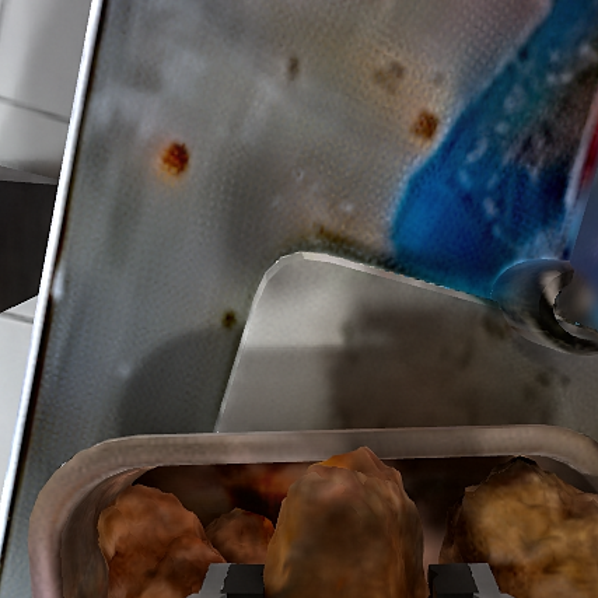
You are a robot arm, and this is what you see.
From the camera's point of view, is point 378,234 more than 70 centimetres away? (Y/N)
N

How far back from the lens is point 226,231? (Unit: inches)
10.8

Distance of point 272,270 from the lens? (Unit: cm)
26.5

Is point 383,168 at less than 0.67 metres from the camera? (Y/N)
Y

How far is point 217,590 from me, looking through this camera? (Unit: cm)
16.4

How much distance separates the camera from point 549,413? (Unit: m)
0.276

